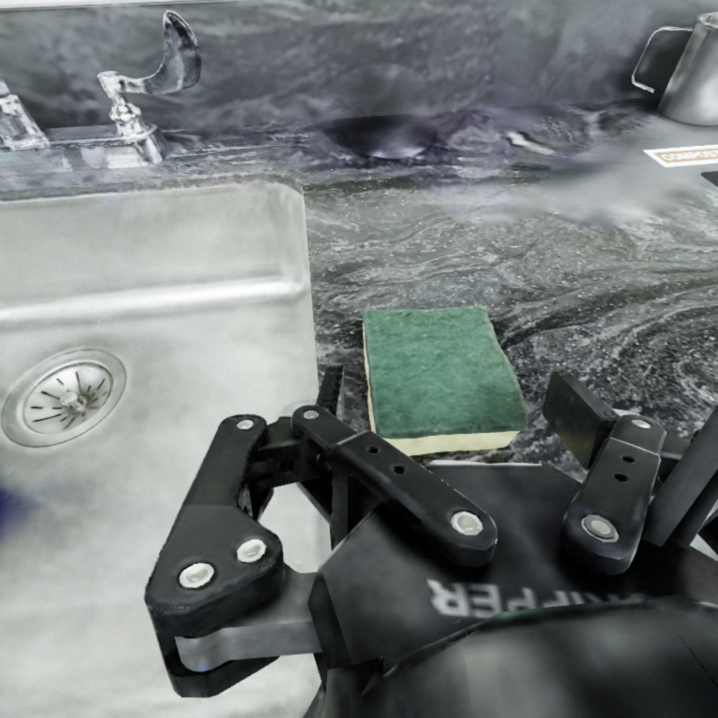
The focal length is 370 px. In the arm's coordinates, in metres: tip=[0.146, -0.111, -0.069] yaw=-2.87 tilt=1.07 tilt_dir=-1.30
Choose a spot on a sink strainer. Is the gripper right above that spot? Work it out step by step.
Sink strainer: at (78, 383)
Spot straight below the gripper: (436, 386)
Error right in the picture ≈ -0.352 m
Error up in the picture ≈ 0.117 m
Picture right, in the arm's axes = (cos(yaw), sin(yaw)) = (cos(-2.87), sin(-2.87)) = (-0.963, -0.268)
Picture up, in the arm's axes = (-sin(yaw), cos(yaw)) = (0.268, -0.963)
Move = error right * picture right + error up * picture up = -0.352 * (-0.963, -0.268) + 0.117 * (0.268, -0.963) = (0.370, -0.018) m
Goal = tip + move = (0.146, -0.111) + (0.370, -0.018) = (0.516, -0.129) m
Distance to move = sqrt(0.370^2 + (-0.018)^2) = 0.370 m
Lined up (within 0.02 m)? 0.370 >= 0.02, so no
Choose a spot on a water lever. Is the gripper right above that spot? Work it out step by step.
Water lever: at (173, 66)
Spot straight below the gripper: (436, 386)
Error right in the picture ≈ -0.195 m
Error up in the picture ≈ 0.263 m
Picture right, in the arm's axes = (cos(yaw), sin(yaw)) = (cos(-2.87), sin(-2.87)) = (-0.963, -0.268)
Picture up, in the arm's axes = (-sin(yaw), cos(yaw)) = (0.268, -0.963)
Move = error right * picture right + error up * picture up = -0.195 * (-0.963, -0.268) + 0.263 * (0.268, -0.963) = (0.258, -0.201) m
Goal = tip + move = (0.146, -0.111) + (0.258, -0.201) = (0.404, -0.312) m
Distance to move = sqrt(0.258^2 + (-0.201)^2) = 0.327 m
Lined up (within 0.02 m)? 0.327 >= 0.02, so no
